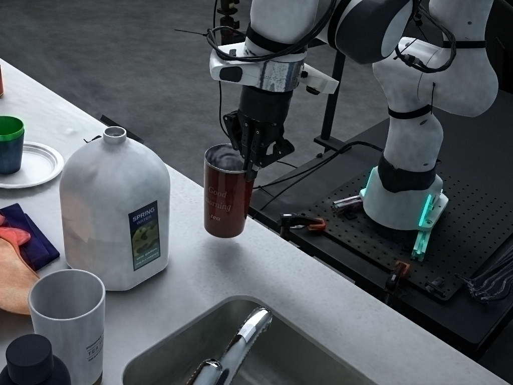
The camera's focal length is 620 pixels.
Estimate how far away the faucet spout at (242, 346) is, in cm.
76.8
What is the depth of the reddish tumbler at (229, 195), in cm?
104.4
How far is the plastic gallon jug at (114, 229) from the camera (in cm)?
96.4
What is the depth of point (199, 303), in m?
0.990
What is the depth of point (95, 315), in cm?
74.2
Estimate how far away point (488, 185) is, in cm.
164.2
